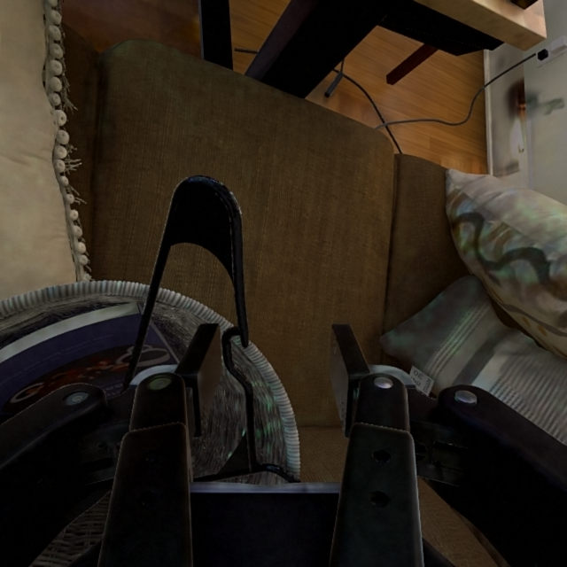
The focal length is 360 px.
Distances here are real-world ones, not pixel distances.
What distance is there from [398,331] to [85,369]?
0.485m

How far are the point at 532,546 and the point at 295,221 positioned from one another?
54.9cm

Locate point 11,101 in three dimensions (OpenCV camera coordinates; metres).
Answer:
(-0.269, -0.180, 0.356)

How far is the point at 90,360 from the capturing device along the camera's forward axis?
34.4 cm

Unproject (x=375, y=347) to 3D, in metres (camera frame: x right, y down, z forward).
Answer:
(0.174, 0.122, 0.683)

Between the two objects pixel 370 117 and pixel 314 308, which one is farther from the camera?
pixel 370 117

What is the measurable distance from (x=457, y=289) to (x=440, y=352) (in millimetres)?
147

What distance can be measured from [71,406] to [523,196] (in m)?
0.787

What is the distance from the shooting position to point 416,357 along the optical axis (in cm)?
60.4

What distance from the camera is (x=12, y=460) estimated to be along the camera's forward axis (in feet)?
0.226

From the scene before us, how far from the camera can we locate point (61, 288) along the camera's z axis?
0.751 ft

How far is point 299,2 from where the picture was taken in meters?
0.508

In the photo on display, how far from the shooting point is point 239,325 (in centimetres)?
23.0

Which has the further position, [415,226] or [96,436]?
[415,226]

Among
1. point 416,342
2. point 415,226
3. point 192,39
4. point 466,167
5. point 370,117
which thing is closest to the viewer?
point 416,342

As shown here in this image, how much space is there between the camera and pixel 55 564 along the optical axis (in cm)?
32.0

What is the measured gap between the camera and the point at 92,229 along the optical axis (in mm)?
485

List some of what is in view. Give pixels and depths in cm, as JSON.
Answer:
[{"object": "black hanger", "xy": [194, 212], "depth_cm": 20.6}]
